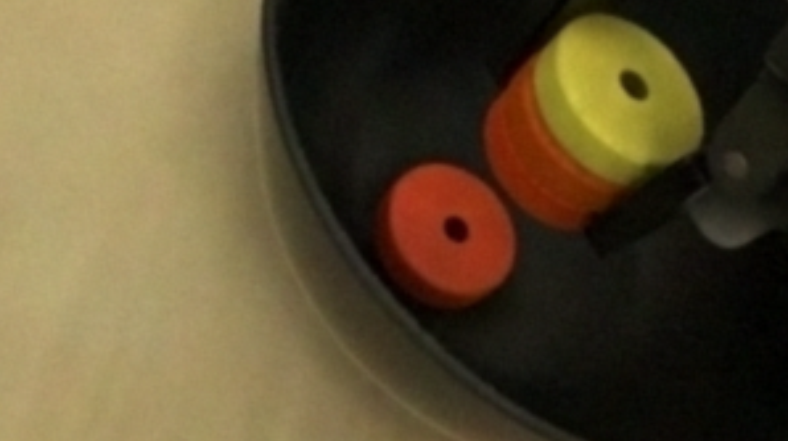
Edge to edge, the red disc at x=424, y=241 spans 3.5cm.
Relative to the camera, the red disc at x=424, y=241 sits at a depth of 20.7cm.
